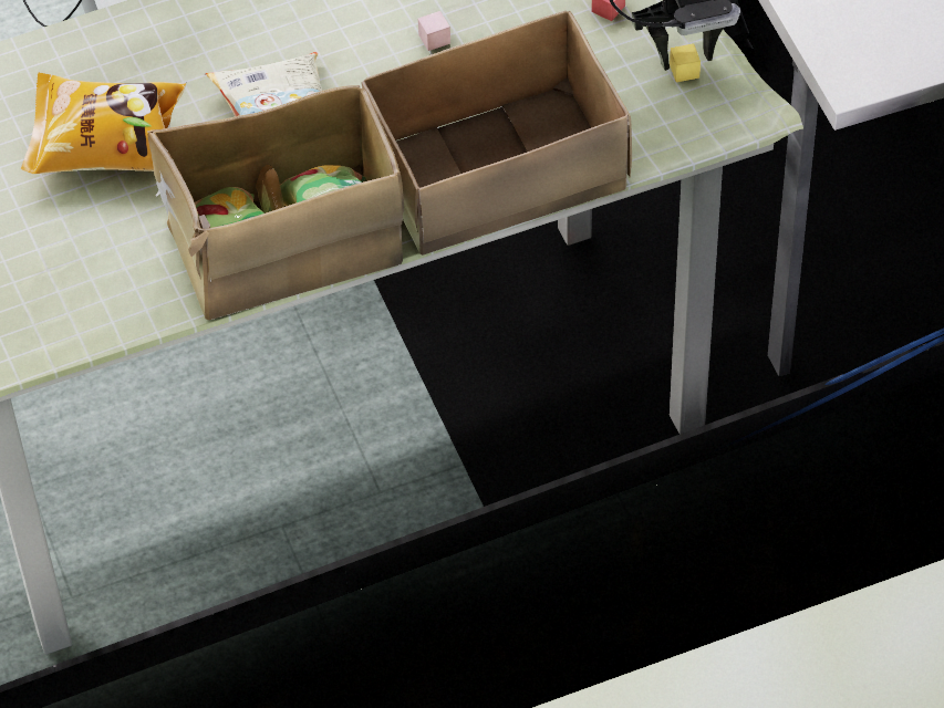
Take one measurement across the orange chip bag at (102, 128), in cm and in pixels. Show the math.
Actual size ≈ 11.9 cm
Endpoints: (100, 169), (106, 83)
Apparent size = √((106 − 100)² + (169 − 83)²) = 86 px
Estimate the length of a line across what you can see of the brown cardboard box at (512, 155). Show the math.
Actual size ≈ 25.4 cm
Endpoints: (475, 39), (533, 219)
Apparent size = √((533 − 475)² + (219 − 39)²) = 189 px
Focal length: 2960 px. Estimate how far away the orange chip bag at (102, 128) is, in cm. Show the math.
Distance = focal length × actual size / apparent size = 2960 × 11.9 / 86 = 409.6 cm
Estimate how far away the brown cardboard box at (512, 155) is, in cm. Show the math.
Distance = focal length × actual size / apparent size = 2960 × 25.4 / 189 = 397.8 cm
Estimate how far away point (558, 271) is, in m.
4.848
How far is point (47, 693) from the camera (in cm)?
435.2
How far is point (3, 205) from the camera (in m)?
4.018
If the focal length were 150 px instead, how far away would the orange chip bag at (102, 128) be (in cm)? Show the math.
Distance = focal length × actual size / apparent size = 150 × 11.9 / 86 = 20.8 cm
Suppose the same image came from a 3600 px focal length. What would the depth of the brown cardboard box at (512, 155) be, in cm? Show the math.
Distance = focal length × actual size / apparent size = 3600 × 25.4 / 189 = 483.8 cm
